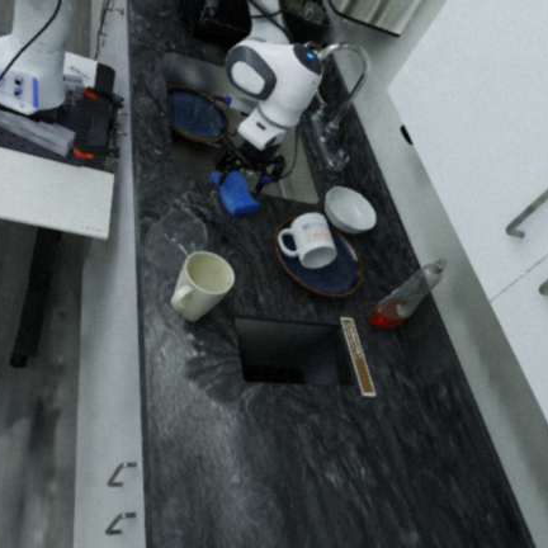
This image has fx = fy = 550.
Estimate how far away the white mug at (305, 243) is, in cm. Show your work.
True size ≈ 11.9 cm
Edge pixels: (297, 218), (314, 268)
Apparent size = √((314 - 297)² + (268 - 218)²) = 53 px
Depth = focal length · true size / apparent size = 550 · 11.9 / 53 = 123.5 cm
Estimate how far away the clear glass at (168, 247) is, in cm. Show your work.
True size ≈ 12.7 cm
Edge pixels: (150, 263), (200, 220)
Apparent size = √((200 - 150)² + (263 - 220)²) = 66 px
Depth = focal length · true size / apparent size = 550 · 12.7 / 66 = 105.8 cm
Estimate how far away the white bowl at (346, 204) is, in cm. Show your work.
True size ≈ 13.8 cm
Edge pixels: (328, 191), (367, 230)
Apparent size = √((367 - 328)² + (230 - 191)²) = 55 px
Depth = focal length · true size / apparent size = 550 · 13.8 / 55 = 138.0 cm
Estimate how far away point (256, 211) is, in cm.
128.7
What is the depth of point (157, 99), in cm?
138.7
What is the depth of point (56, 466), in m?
1.59
